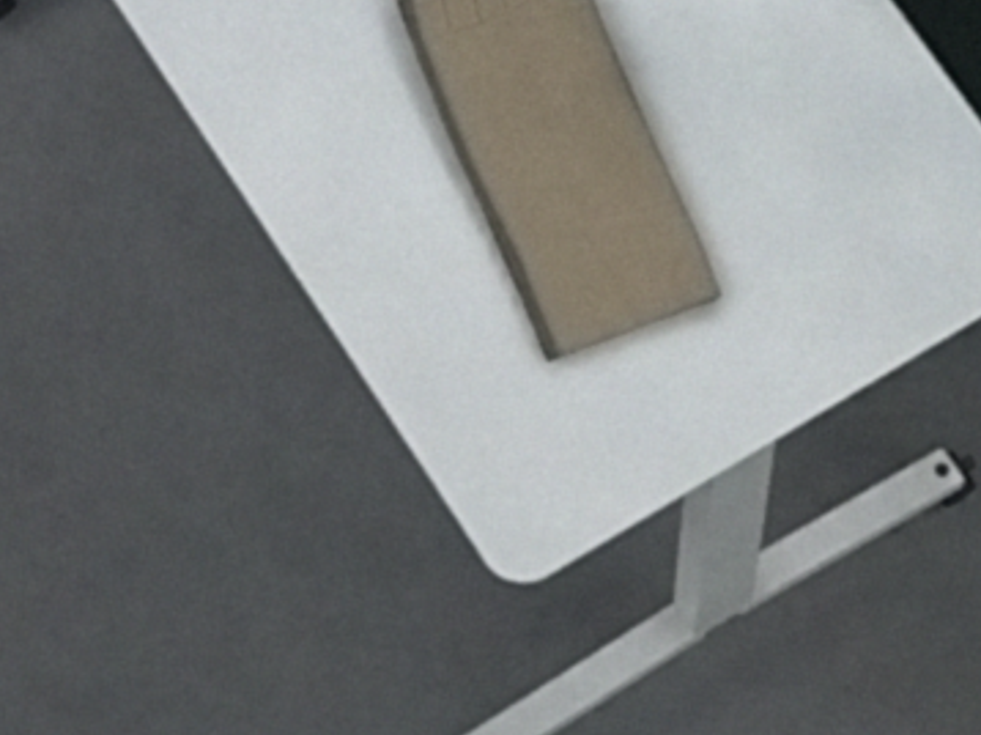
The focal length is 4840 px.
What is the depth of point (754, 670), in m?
4.98
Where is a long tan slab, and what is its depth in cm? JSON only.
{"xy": [585, 187], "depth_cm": 431.4}
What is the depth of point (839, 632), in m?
5.00
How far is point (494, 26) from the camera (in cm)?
436.9
